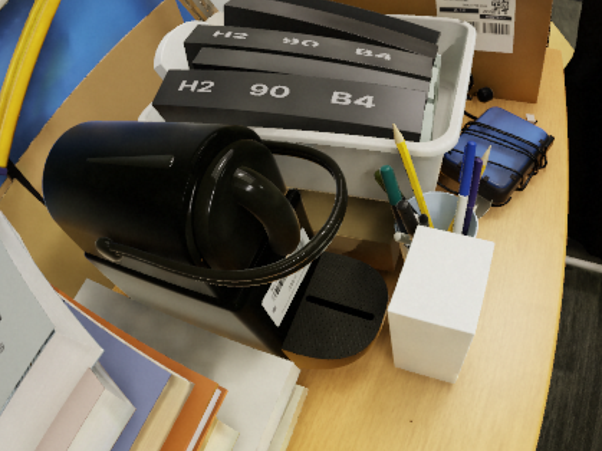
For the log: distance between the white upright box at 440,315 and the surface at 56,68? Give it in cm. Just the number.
74.1
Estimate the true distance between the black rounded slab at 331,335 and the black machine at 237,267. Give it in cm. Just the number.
11.3
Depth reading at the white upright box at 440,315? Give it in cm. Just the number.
23.3
